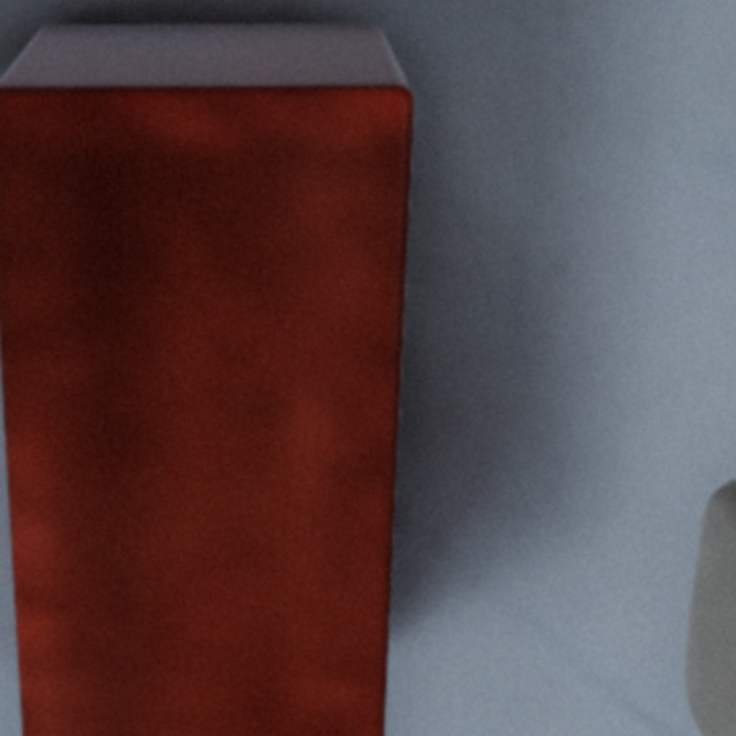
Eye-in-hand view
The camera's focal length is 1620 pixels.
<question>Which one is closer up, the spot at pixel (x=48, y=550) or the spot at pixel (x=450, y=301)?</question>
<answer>the spot at pixel (x=48, y=550)</answer>
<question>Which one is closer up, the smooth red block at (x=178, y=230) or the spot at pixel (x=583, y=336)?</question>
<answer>the smooth red block at (x=178, y=230)</answer>
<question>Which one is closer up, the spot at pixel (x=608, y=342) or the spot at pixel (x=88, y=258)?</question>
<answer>the spot at pixel (x=88, y=258)</answer>
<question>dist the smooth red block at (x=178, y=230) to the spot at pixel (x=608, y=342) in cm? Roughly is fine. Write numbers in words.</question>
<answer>five centimetres</answer>
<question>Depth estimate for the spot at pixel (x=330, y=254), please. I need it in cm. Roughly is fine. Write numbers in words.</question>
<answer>eleven centimetres</answer>
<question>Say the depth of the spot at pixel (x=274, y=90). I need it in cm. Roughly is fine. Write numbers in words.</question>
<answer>eleven centimetres</answer>
